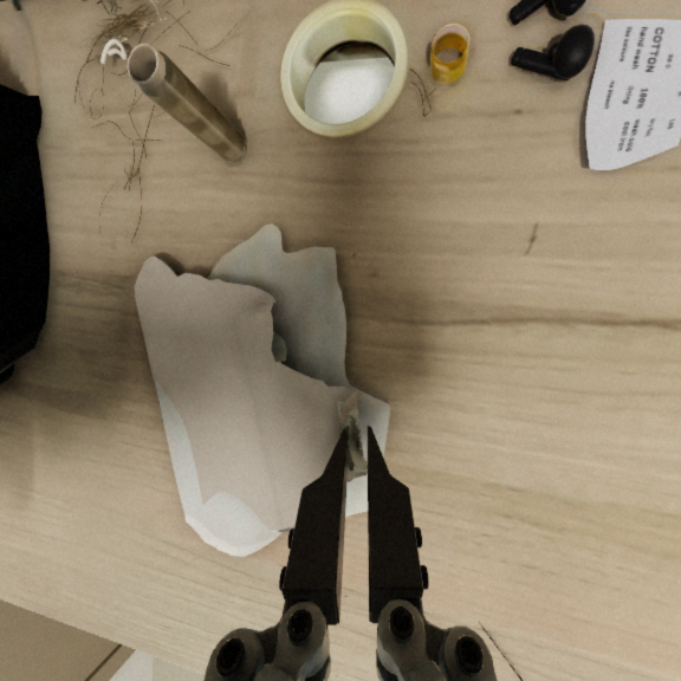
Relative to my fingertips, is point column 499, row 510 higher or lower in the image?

In the image, point column 499, row 510 appears lower than the fingertips.

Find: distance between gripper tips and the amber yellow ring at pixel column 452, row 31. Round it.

The distance from the fingertips to the amber yellow ring at pixel column 452, row 31 is 8 inches.

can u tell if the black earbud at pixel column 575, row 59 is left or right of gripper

To reach the black earbud at pixel column 575, row 59, the hand has to go right.

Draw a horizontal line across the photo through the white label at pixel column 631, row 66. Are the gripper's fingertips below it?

Yes.

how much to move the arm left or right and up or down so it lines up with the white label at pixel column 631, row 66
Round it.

Lining the jaws up with the white label at pixel column 631, row 66 requires a translation of 5 inches right and 6 inches up.

